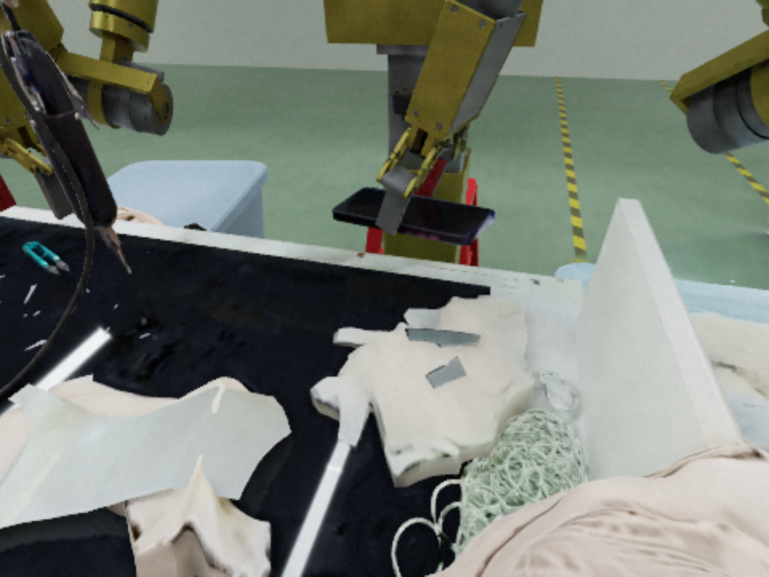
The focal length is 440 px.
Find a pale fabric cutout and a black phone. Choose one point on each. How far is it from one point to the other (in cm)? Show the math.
Pale fabric cutout: at (92, 470), depth ≈ 32.1 cm
Black phone: at (441, 221), depth ≈ 44.4 cm
Difference across the image ≈ 34.0 cm
Depth difference = 44.4 - 32.1 = 12.3 cm
Straight-line distance = √(difference across the image² + depth difference²) = √(34.0² + 12.3²) = 36.2 cm
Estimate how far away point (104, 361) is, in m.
0.434
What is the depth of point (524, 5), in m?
0.560
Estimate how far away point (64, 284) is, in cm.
53.9
